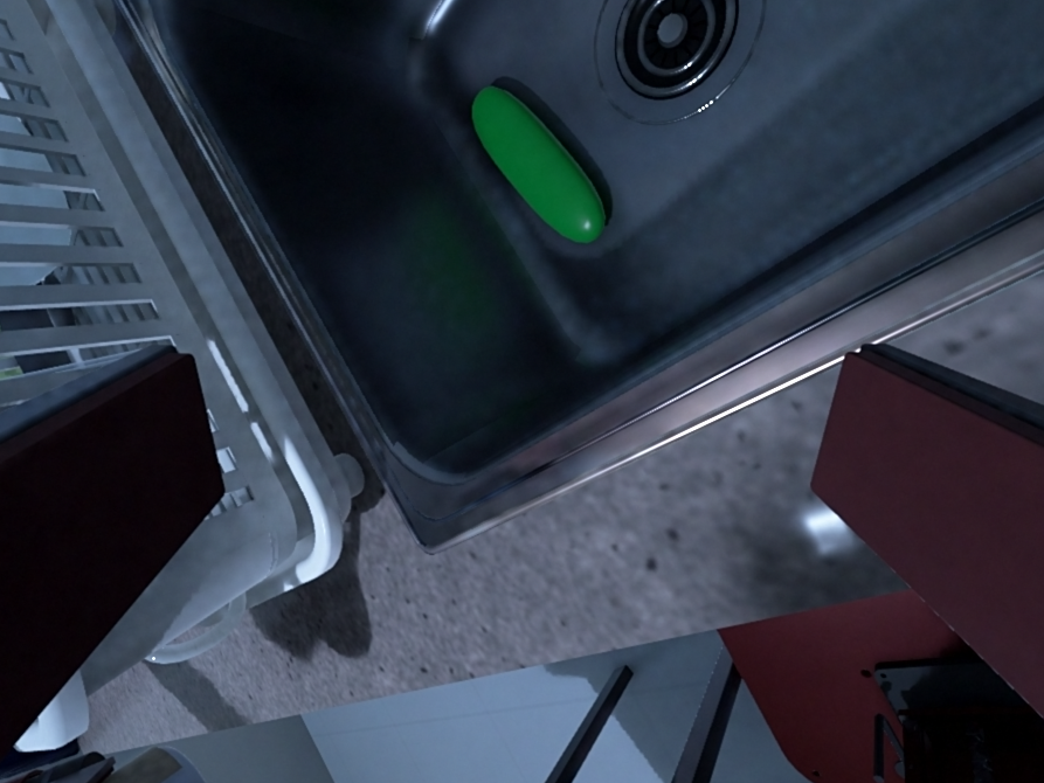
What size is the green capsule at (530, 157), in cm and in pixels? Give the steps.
Real size ≈ 14.9 cm
Endpoints: (478, 94), (597, 237)
Apparent size = √((597 − 478)² + (237 − 94)²) = 186 px
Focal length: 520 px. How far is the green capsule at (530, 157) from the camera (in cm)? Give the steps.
Distance = focal length × real size / apparent size = 520 × 14.9 / 186 = 41.7 cm
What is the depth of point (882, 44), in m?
0.289
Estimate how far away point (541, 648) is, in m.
0.256
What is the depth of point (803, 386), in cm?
16.3
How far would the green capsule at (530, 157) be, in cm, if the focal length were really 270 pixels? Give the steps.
Distance = focal length × real size / apparent size = 270 × 14.9 / 186 = 21.6 cm
